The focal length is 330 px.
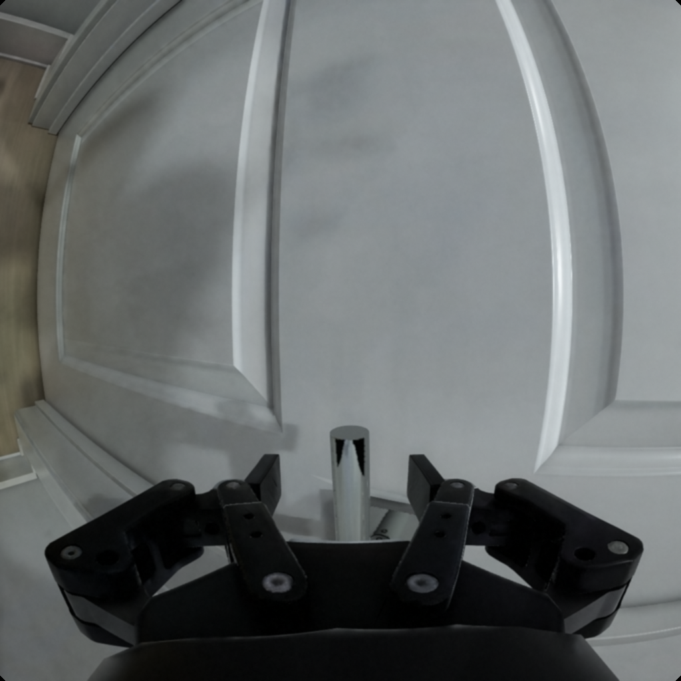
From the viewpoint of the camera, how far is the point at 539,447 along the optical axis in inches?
6.27

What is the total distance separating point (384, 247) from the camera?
19.1 cm

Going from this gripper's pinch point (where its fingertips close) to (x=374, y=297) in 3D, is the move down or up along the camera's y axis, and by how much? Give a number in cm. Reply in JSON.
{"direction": "up", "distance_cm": 8.8}

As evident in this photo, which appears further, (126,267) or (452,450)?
(126,267)

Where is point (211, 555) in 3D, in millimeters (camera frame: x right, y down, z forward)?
(-122, 203, 248)

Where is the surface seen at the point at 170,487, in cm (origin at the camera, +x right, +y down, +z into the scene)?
(-5.6, 4.9, 9.2)

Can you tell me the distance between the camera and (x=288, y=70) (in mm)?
209

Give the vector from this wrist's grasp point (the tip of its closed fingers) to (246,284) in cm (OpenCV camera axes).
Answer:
(-7.7, -10.7, 10.5)

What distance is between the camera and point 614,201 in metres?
0.13

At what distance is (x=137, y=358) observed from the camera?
341 mm

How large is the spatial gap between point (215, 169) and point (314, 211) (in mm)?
125

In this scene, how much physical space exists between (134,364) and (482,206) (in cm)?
39.6

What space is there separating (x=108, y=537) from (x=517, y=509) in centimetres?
11.8

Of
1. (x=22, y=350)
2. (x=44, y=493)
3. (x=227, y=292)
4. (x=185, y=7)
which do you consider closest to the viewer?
(x=227, y=292)

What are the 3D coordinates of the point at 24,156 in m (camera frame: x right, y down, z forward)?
(-0.835, -0.487, 0.481)

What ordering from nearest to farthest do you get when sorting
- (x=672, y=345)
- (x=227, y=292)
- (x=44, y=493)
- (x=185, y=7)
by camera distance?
(x=672, y=345)
(x=227, y=292)
(x=185, y=7)
(x=44, y=493)

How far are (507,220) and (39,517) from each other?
0.80 m

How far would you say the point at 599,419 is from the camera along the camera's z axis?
0.486 ft

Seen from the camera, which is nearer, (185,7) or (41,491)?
(185,7)

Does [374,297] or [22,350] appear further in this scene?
[22,350]

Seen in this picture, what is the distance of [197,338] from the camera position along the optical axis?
279 mm

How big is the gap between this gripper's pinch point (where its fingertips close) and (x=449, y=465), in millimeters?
76

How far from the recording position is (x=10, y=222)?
0.49 meters

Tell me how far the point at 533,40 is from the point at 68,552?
1.108 feet

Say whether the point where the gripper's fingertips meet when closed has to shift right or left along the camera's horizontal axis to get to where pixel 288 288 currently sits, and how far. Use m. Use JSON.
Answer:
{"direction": "left", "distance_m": 0.038}

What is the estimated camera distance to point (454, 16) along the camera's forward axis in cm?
14.5

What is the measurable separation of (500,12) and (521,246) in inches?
7.31
